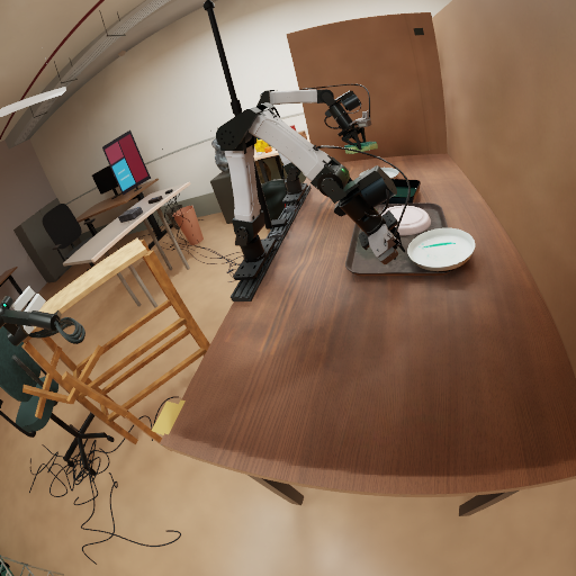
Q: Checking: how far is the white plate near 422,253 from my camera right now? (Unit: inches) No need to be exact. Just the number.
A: 28
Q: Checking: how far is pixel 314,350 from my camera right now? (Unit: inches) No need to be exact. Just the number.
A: 23
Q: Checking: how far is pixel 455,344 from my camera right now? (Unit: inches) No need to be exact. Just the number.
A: 20
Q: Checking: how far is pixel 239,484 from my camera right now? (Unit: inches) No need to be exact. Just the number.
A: 42
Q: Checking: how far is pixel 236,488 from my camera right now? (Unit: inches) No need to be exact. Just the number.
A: 41
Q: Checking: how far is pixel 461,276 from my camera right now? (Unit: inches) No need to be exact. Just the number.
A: 25
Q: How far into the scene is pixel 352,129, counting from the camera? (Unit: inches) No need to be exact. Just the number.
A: 39
